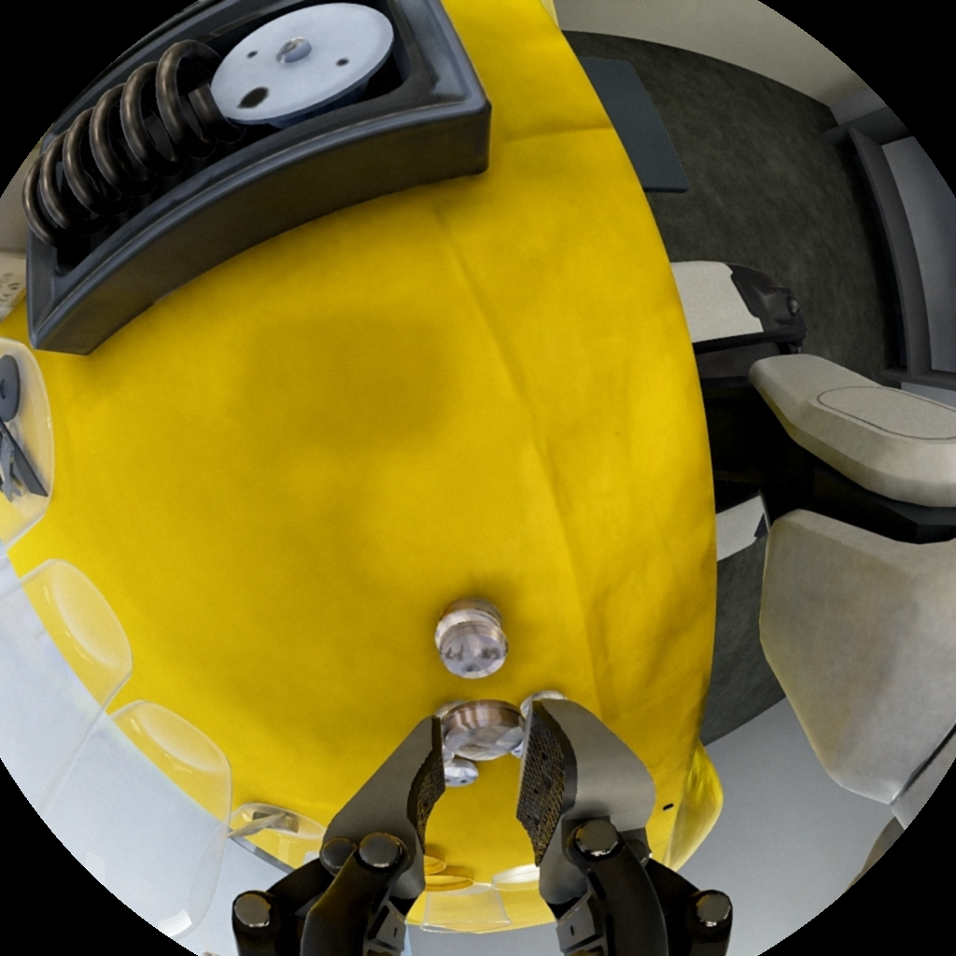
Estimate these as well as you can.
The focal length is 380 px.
Can you see if the dark coil spring is left of the fingertips? Answer: Yes.
How far am I from the clear tub at <481, 896>, measured at the fingertips? Answer: 0.409 m.
Along the gripper's pointing direction, would the dark coil spring lie beyond a 0.057 m advance? Answer: No.
